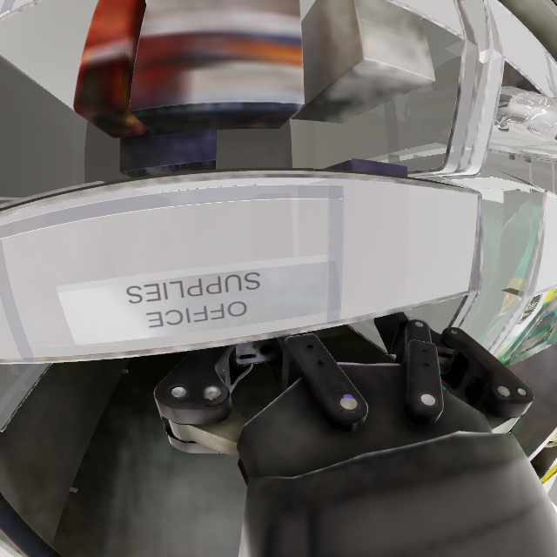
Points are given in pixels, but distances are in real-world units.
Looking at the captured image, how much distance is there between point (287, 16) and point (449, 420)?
165 millimetres

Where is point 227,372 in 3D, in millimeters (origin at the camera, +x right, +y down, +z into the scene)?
(-20, 36, 100)

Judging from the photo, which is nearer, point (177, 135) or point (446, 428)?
point (446, 428)

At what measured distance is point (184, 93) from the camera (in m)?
0.080

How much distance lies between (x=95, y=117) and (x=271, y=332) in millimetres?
131

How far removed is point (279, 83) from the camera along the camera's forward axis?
0.283 feet

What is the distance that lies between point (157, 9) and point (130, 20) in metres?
0.029

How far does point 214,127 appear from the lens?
0.119 metres

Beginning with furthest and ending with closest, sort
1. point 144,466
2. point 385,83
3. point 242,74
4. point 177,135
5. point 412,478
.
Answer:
1. point 144,466
2. point 177,135
3. point 385,83
4. point 242,74
5. point 412,478

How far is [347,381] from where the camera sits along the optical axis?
7.6cm

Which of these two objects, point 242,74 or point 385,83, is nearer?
point 242,74

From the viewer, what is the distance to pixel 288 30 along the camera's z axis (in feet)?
0.262

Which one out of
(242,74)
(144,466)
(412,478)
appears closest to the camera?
(412,478)

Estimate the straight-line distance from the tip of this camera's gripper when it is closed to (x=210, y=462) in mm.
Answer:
188

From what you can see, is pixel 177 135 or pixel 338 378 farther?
pixel 177 135

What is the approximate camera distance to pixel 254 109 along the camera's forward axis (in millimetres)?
95

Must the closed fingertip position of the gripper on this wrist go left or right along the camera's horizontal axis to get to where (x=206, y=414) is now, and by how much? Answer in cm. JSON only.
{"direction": "left", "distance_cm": 5.7}

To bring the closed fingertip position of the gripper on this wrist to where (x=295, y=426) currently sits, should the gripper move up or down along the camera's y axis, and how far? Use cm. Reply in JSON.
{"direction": "down", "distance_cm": 2.7}

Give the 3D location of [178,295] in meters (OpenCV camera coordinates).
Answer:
(-0.027, 0.005, 0.071)

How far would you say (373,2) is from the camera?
74mm

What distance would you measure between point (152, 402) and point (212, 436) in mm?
277

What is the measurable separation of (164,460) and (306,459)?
8.79 inches

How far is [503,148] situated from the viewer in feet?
0.677

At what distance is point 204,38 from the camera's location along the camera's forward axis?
74 mm

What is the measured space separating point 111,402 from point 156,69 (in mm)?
351

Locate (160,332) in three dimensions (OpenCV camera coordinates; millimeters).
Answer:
(-34, 15, 71)

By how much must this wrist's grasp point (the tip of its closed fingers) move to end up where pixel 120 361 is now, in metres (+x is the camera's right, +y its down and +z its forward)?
(-0.271, 0.109, 0.175)
